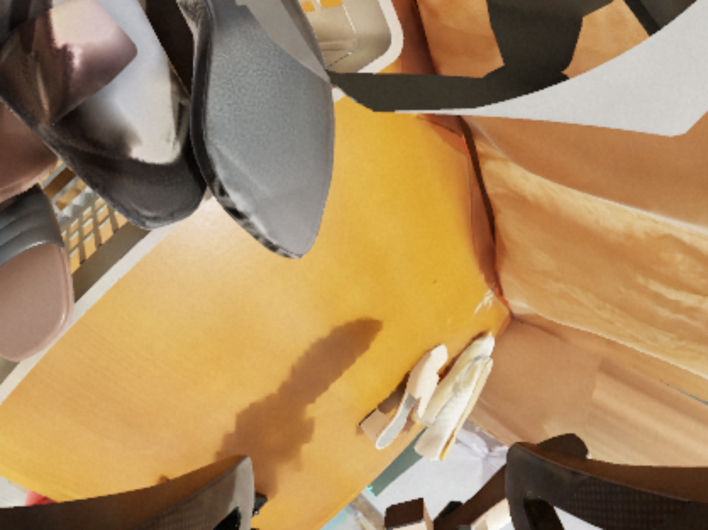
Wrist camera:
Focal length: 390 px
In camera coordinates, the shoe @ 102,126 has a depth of 15.1 centimeters.
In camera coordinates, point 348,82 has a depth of 1.8 centimeters.
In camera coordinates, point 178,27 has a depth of 20.7 centimeters.
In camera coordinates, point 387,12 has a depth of 22.8 centimeters.
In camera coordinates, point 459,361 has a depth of 76.9 centimeters.
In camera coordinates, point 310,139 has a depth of 19.6 centimeters.
